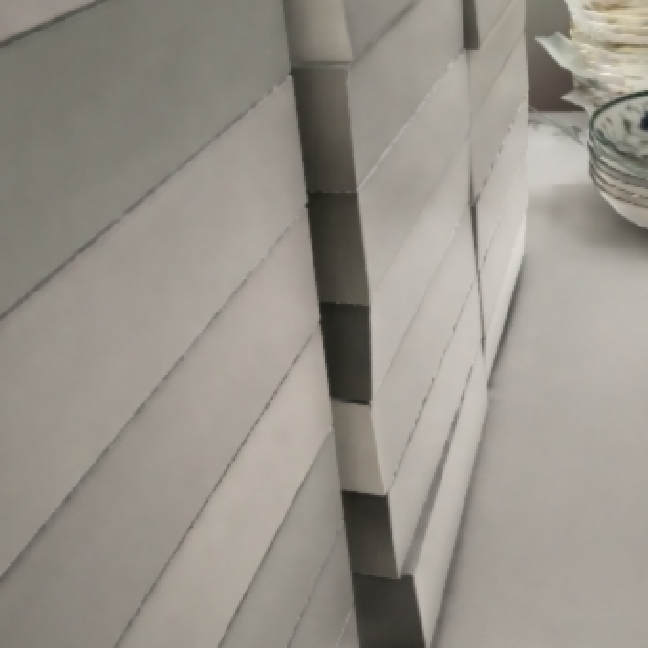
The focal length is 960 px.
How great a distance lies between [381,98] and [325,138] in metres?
0.039

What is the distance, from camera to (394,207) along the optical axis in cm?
35.8

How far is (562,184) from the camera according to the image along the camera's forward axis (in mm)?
849

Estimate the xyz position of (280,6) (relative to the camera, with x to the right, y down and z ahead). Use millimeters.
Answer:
(-13, -93, 274)

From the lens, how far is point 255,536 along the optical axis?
288 mm

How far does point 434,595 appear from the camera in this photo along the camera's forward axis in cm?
43.5

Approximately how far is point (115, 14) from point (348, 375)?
7.46 inches

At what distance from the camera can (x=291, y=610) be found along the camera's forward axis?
1.061 feet

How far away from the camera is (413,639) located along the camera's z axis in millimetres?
416

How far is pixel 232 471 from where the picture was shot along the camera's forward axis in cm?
26.9

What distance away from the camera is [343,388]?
0.360 m

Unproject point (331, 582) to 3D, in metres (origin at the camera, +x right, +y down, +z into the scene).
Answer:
(0.003, 0.095, 0.363)

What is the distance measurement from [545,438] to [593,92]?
487 millimetres

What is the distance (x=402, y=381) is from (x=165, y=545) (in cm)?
18.0

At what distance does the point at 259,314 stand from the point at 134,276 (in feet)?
0.236

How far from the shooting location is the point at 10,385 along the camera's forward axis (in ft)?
0.566

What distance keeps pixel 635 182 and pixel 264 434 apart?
1.679 feet

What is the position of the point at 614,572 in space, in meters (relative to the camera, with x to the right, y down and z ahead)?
(0.135, 0.114, 0.450)
